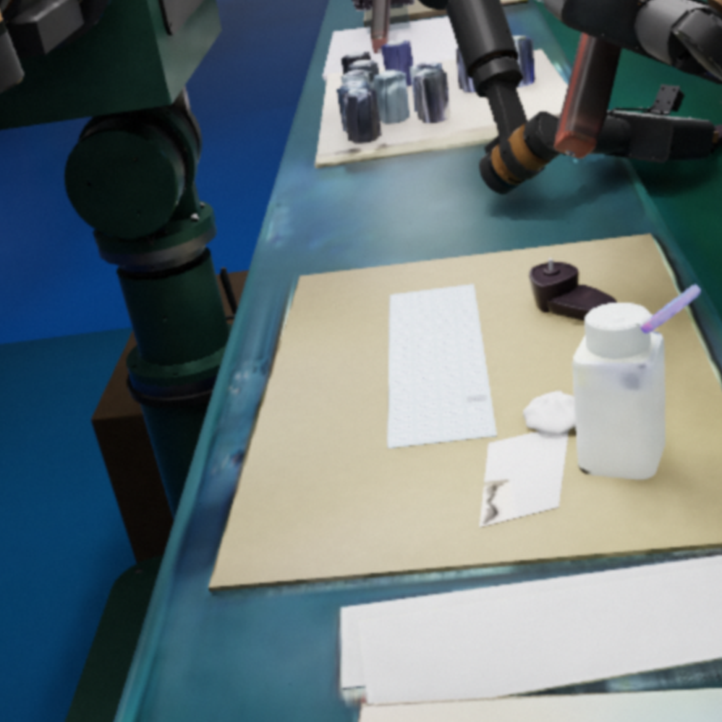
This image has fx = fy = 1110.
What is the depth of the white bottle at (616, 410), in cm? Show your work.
True size ~ 12.4 cm
Edges: (601, 475), (641, 306)
Size in pixels = sqrt((641 - 601)**2 + (475 - 306)**2) = 174 px
Depth = focal length * true size / size in pixels = 1110 * 12.4 / 174 = 79.1 cm
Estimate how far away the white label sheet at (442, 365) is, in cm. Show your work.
True size ~ 8.6 cm
Edges: (388, 372), (485, 360)
Size in pixels = sqrt((485 - 388)**2 + (372 - 360)**2) = 98 px
Depth = focal length * true size / size in pixels = 1110 * 8.6 / 98 = 97.4 cm
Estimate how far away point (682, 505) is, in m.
0.755
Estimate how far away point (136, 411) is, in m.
1.667
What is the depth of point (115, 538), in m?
2.206
